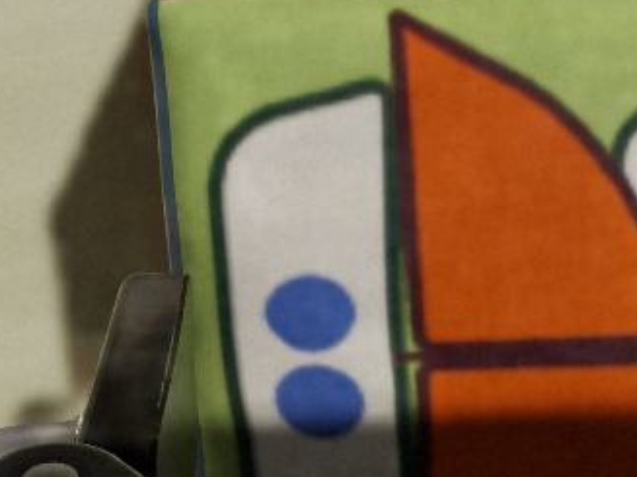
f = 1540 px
<question>Depth of the spot at 610,92 from the viewer, in cm? Roughly is fine.</question>
<answer>15</answer>
<question>The spot at 394,215 vs the spot at 22,285: is the first one farther from the camera? Reply YES or NO.</question>
<answer>NO</answer>
<question>Estimate the camera's range to the spot at 634,115. In cm, please. Roughly is fine.</question>
<answer>15</answer>
<question>Is the camera closer to the spot at 57,468 than to the spot at 197,104? Reply YES or NO.</question>
<answer>YES</answer>
<question>Depth reading at the spot at 441,238, in cm? Roughly is fine.</question>
<answer>15</answer>
